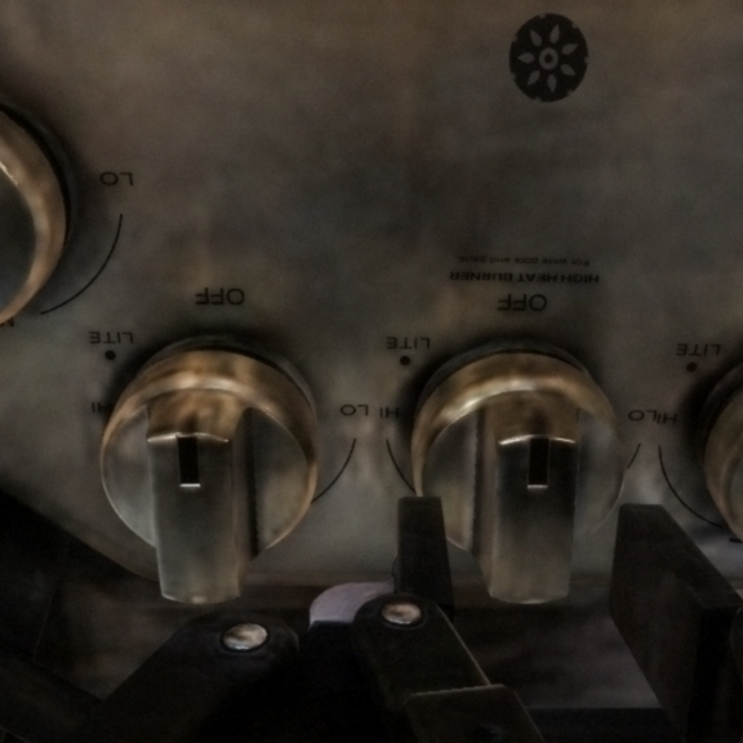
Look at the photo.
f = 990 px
Q: Pixel (75, 163): how far in front of the fingers, along the direction the hand points? Reply in plain English.
A: The axial distance from the jaws to pixel (75, 163) is 4.0 cm.
Q: What's the distance from the claw tips to the stove knob @ (556, 457)? Reply in plain English.
A: From the fingertips, the distance to the stove knob @ (556, 457) comes to 1.7 cm.
Q: What's the left-right and up-down distance between where the gripper is pointing and pixel (75, 163)? Reply in plain English.
A: Centering the claw on pixel (75, 163) means moving it 8.2 cm left and 6.2 cm up.
Q: In the gripper's own coordinates, how far up or down is pixel (190, 302) from its approach axis? Reply in plain English.
A: The up/down offset of pixel (190, 302) from the tool axis, in the end effector's frame, is 3.3 cm up.
Q: Figure out whether pixel (190, 302) lies left or right of the hand. Reply in plain English.
A: In this image, pixel (190, 302) sits on the gripper's left.
Q: How far must the arm move sideways so the gripper is aligned with pixel (281, 406)? Reply in plain English.
A: Relative to the jaws, the side-to-side position of pixel (281, 406) is 4.3 cm left.
